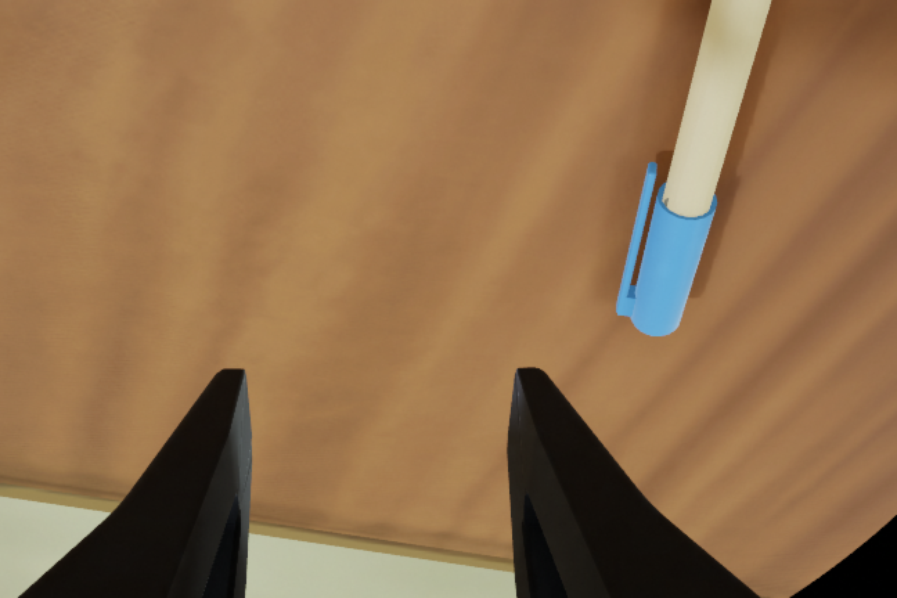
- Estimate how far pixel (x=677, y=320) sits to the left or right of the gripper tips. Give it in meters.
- 0.064 m to the right.
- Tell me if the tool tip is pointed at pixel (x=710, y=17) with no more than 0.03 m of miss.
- No.
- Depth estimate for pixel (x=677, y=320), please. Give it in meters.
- 0.243 m.
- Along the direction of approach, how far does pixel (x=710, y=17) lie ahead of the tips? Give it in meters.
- 0.073 m.
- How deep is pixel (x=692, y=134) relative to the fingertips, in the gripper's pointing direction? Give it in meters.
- 0.075 m.
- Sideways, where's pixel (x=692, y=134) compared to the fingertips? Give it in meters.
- 0.056 m to the right.
